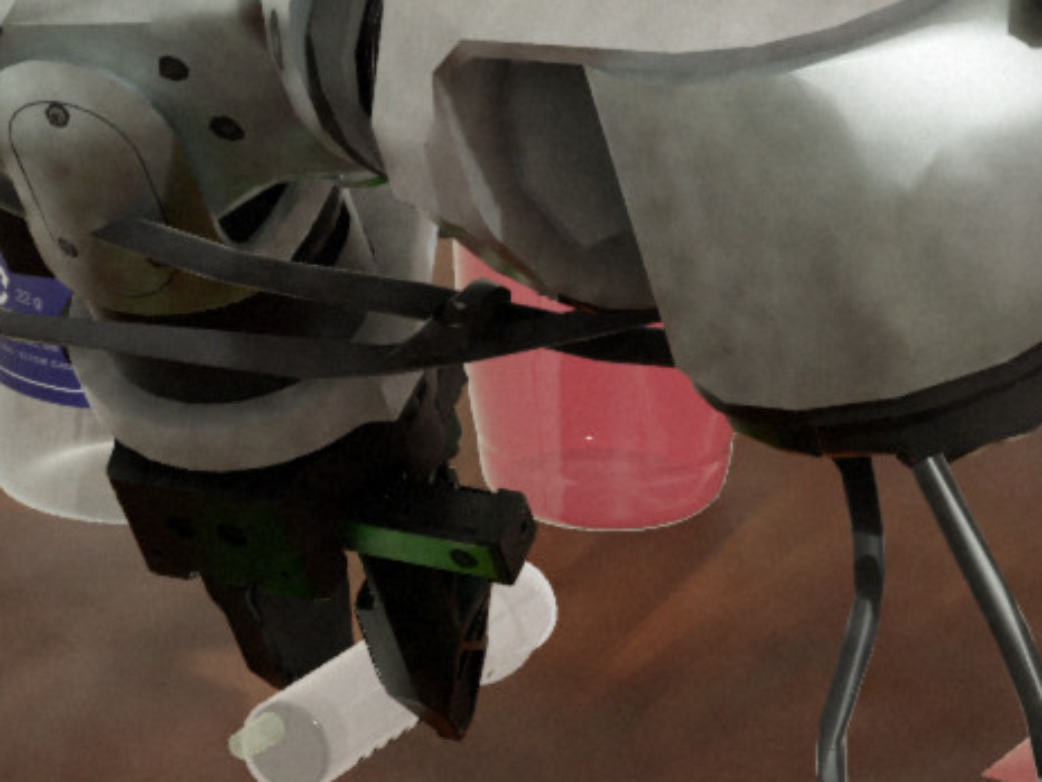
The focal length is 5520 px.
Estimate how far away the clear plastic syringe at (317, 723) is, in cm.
97.4
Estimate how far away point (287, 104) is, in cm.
86.7
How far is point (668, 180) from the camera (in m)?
0.740
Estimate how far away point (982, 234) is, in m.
0.723
